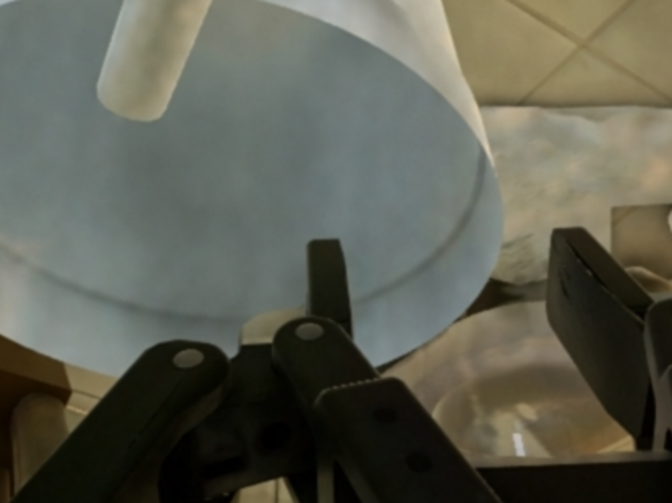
Give me the range from the camera to pixel x=10, y=384.
Options: 33 cm | 60 cm
33 cm
What's the camera's distance to pixel x=528, y=487?
Options: 6 cm | 10 cm
10 cm
How far away does pixel x=552, y=76 sit from the point where this was shot?
Options: 78 cm | 41 cm
41 cm
Is pixel x=496, y=101 more distant from the camera than 56 cm?
Options: Yes | No
No
Judging from the image, how far is pixel x=68, y=484 from pixel x=496, y=101?
Options: 36 cm | 19 cm
36 cm
Give the 3D distance separating pixel x=433, y=126 and pixel x=552, y=76.
Options: 19 cm | 10 cm
19 cm
Guess how far pixel x=433, y=126 is from the lens.
Options: 25 cm | 12 cm
25 cm
how far is it pixel x=538, y=498 to pixel x=10, y=384
Options: 28 cm | 54 cm
28 cm
